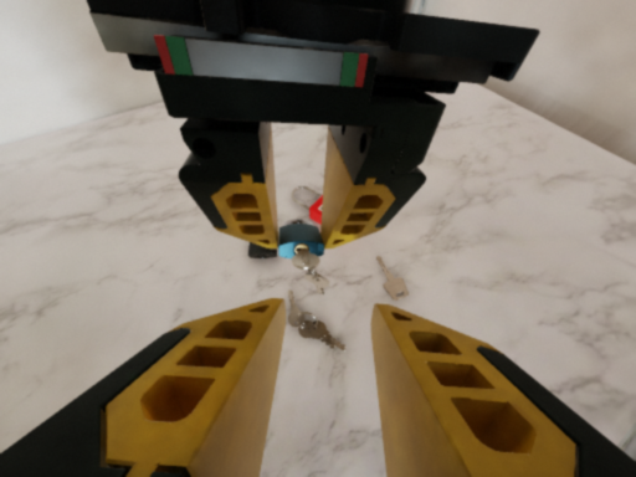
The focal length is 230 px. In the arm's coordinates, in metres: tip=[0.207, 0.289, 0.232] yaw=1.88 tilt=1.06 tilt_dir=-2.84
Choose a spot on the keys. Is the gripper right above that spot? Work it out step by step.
Keys: pixel (311, 258)
Going straight down, the gripper lands at: (324, 346)
Gap right in the image ≈ -0.009 m
Gap up in the image ≈ 0.024 m
Image right, in the arm's axes = (cos(yaw), sin(yaw)) = (cos(1.88), sin(1.88)) = (-0.304, 0.953)
Image up, in the arm's axes = (-sin(yaw), cos(yaw)) = (-0.953, -0.304)
Move = gap right × image right + gap up × image up = -0.009 × (-0.304, 0.953) + 0.024 × (-0.953, -0.304) = (-0.020, -0.016) m
Target = tip + move = (0.207, 0.289) + (-0.020, -0.016) = (0.187, 0.273) m
Distance to move = √((-0.020)² + (-0.016)²) = 0.026 m
Lined up (within 0.02 m)? 0.026 ≥ 0.02, so no
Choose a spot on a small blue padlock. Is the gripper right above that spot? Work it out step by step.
Small blue padlock: pixel (301, 232)
Going straight down, the gripper lands at: (324, 346)
Gap right in the image ≈ -0.017 m
Gap up in the image ≈ 0.043 m
Image right, in the arm's axes = (cos(yaw), sin(yaw)) = (cos(1.88), sin(1.88)) = (-0.304, 0.953)
Image up, in the arm's axes = (-sin(yaw), cos(yaw)) = (-0.953, -0.304)
Move = gap right × image right + gap up × image up = -0.017 × (-0.304, 0.953) + 0.043 × (-0.953, -0.304) = (-0.036, -0.029) m
Target = tip + move = (0.207, 0.289) + (-0.036, -0.029) = (0.171, 0.260) m
Distance to move = √((-0.036)² + (-0.029)²) = 0.046 m
Lined up (within 0.02 m)? 0.046 ≥ 0.02, so no
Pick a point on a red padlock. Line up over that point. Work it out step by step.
Red padlock: pixel (314, 208)
Going straight down, the gripper lands at: (324, 346)
Gap right in the image ≈ -0.019 m
Gap up in the image ≈ 0.149 m
Image right, in the arm's axes = (cos(yaw), sin(yaw)) = (cos(1.88), sin(1.88)) = (-0.304, 0.953)
Image up, in the arm's axes = (-sin(yaw), cos(yaw)) = (-0.953, -0.304)
Move = gap right × image right + gap up × image up = -0.019 × (-0.304, 0.953) + 0.149 × (-0.953, -0.304) = (-0.136, -0.063) m
Target = tip + move = (0.207, 0.289) + (-0.136, -0.063) = (0.071, 0.226) m
Distance to move = √((-0.136)² + (-0.063)²) = 0.150 m
Lined up to begin with (within 0.02 m)? 0.150 ≥ 0.02, so no
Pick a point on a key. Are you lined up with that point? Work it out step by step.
Key: pixel (394, 286)
Going straight down, the gripper lands at: (324, 346)
Gap right in the image ≈ 0.071 m
Gap up in the image ≈ 0.062 m
Image right, in the arm's axes = (cos(yaw), sin(yaw)) = (cos(1.88), sin(1.88)) = (-0.304, 0.953)
Image up, in the arm's axes = (-sin(yaw), cos(yaw)) = (-0.953, -0.304)
Move = gap right × image right + gap up × image up = 0.071 × (-0.304, 0.953) + 0.062 × (-0.953, -0.304) = (-0.081, 0.049) m
Target = tip + move = (0.207, 0.289) + (-0.081, 0.049) = (0.126, 0.338) m
Distance to move = √((-0.081)² + 0.049²) = 0.095 m
Lined up (within 0.02 m)? 0.095 ≥ 0.02, so no
